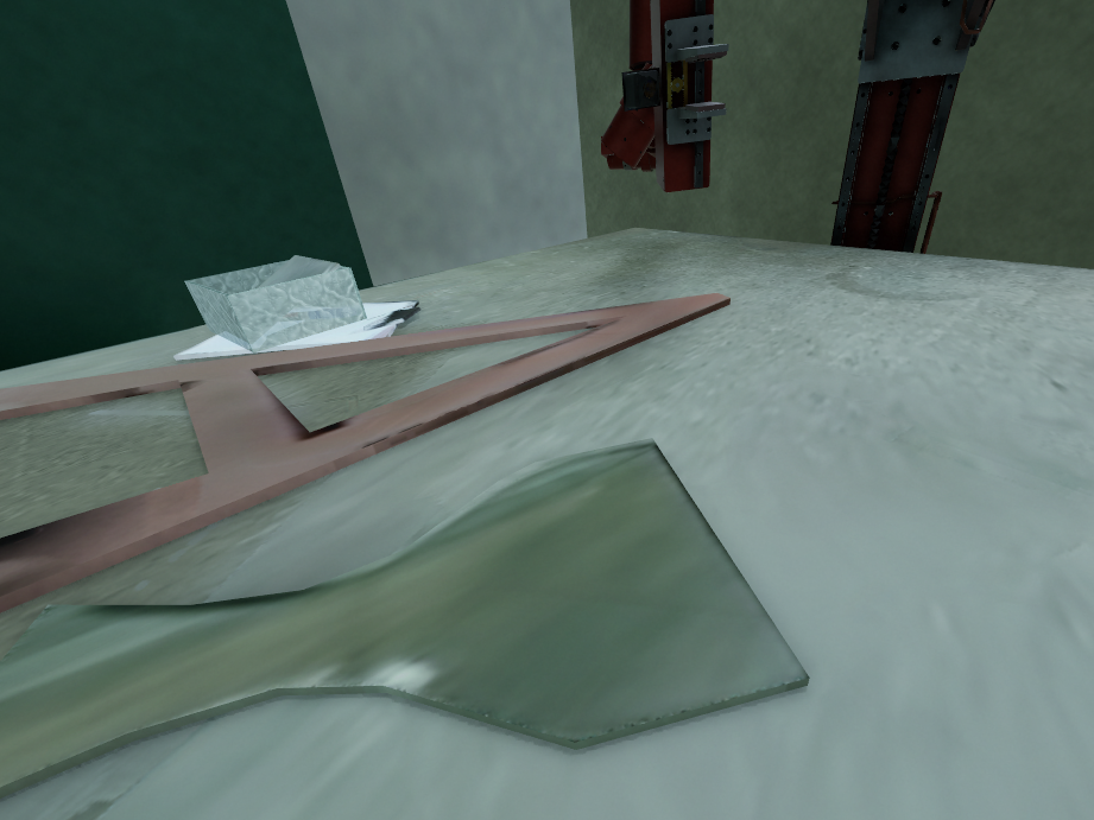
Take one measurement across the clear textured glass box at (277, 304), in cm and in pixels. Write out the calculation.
Physical span ≈ 18.5 cm
Edges: (204, 319), (357, 288)
Span in the image = √((357 − 204)² + (319 − 288)²) = 156 px
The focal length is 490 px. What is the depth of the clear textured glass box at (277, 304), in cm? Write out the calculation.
Depth = focal length × physical span ÷ span in the image = 490 × 18.5 ÷ 156 = 58.1 cm
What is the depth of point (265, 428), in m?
0.373
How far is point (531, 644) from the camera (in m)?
0.201
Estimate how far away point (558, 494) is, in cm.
28.6
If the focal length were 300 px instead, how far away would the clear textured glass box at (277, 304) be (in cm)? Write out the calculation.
Depth = focal length × physical span ÷ span in the image = 300 × 18.5 ÷ 156 = 35.6 cm
